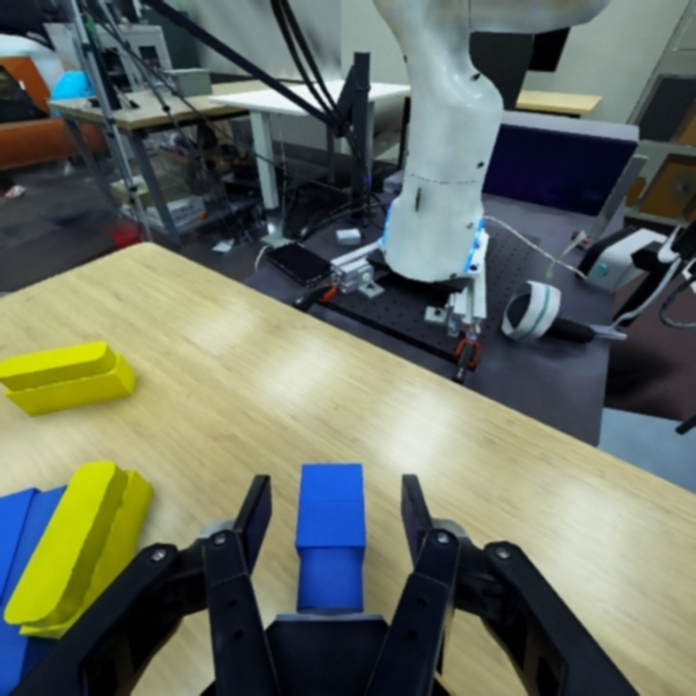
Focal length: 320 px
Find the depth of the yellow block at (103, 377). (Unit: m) 0.324
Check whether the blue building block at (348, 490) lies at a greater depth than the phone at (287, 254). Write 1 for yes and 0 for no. 0
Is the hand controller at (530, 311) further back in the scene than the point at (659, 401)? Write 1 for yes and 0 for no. 0
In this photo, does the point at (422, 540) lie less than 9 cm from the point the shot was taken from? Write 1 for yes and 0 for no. 0
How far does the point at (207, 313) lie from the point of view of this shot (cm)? 45.7
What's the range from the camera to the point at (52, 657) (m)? 0.076
